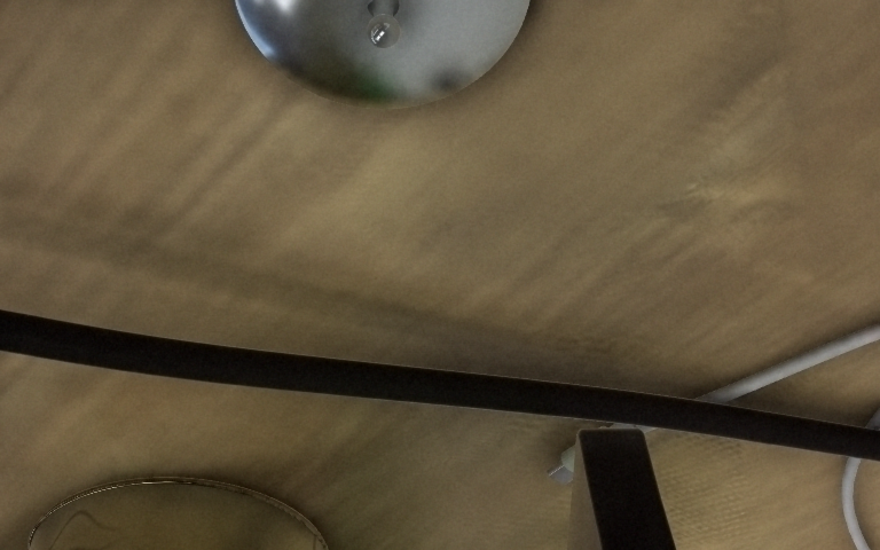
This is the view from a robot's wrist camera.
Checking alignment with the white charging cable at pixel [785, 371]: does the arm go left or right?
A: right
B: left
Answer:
A
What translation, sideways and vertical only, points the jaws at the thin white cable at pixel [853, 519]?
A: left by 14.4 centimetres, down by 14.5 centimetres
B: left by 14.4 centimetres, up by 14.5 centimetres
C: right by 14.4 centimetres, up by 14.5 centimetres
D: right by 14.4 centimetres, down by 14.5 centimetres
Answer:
D
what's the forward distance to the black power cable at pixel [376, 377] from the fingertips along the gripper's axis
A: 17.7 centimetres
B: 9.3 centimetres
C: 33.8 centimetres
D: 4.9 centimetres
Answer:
B
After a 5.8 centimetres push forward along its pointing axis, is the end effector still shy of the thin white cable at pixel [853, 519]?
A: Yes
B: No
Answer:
A
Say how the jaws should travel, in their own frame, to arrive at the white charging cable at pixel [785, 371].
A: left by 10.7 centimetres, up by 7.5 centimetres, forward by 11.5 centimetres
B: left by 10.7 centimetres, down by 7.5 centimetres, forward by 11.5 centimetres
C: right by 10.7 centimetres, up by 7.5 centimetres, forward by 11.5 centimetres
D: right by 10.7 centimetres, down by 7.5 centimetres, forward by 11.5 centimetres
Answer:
D
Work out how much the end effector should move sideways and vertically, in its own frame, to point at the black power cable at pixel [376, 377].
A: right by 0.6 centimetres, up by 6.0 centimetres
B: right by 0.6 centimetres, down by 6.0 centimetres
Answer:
B
